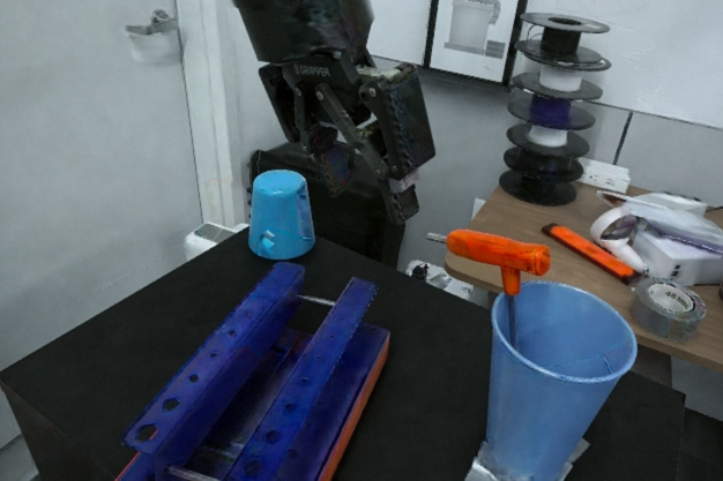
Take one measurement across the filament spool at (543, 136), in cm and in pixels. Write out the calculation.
True size ≈ 20.2 cm
Edge pixels: (506, 133), (587, 141)
Size in pixels = sqrt((587 - 506)^2 + (141 - 133)^2) = 81 px
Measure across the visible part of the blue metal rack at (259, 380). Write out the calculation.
True size ≈ 12.7 cm
Edge pixels: (202, 343), (338, 464)
Size in pixels = sqrt((338 - 202)^2 + (464 - 343)^2) = 182 px
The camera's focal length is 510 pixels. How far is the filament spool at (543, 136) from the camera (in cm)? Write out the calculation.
Distance from the camera = focal length * true size / size in pixels = 510 * 20.2 / 81 = 127.2 cm
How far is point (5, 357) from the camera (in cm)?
128.7
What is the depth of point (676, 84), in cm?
127.4
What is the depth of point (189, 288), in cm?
53.0
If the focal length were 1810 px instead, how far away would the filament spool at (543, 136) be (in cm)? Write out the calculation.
Distance from the camera = focal length * true size / size in pixels = 1810 * 20.2 / 81 = 451.4 cm
